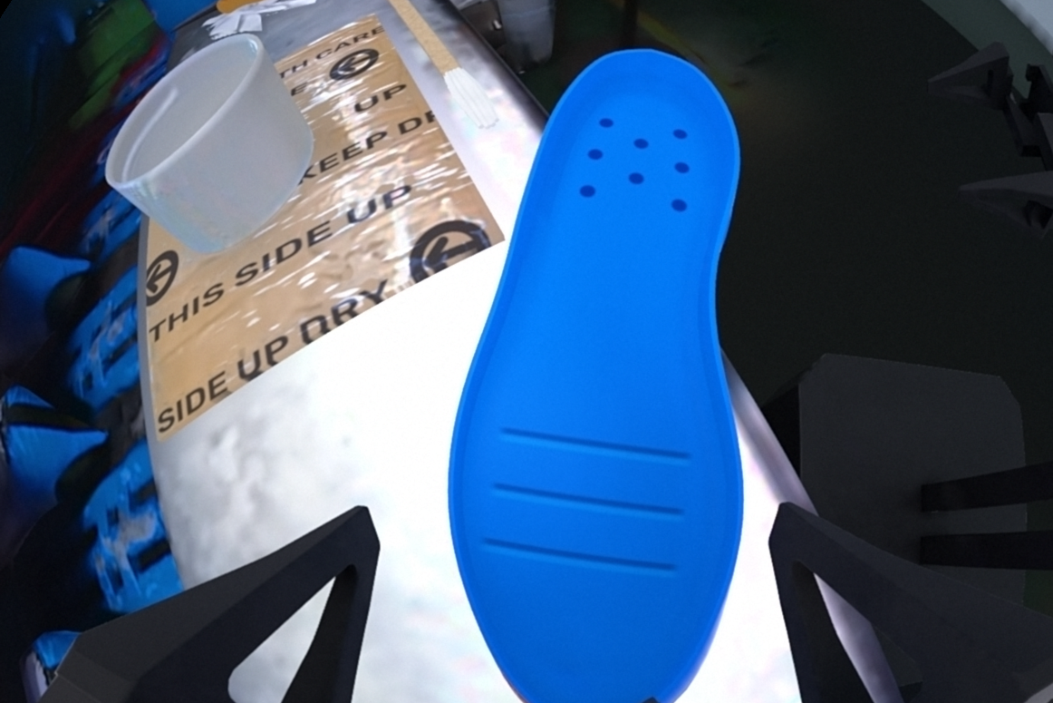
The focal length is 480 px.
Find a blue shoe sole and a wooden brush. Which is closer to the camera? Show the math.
Blue shoe sole: at (632, 580), depth ≈ 13.2 cm
Wooden brush: at (468, 101), depth ≈ 19.0 cm
Depths: 13.2 < 19.0
Closer to the camera: blue shoe sole
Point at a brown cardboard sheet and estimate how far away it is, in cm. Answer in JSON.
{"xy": [382, 192], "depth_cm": 17.9}
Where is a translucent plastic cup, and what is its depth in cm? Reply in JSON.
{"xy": [187, 173], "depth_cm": 12.7}
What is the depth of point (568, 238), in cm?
15.2
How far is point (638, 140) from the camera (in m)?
0.16
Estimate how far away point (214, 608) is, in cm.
5.1
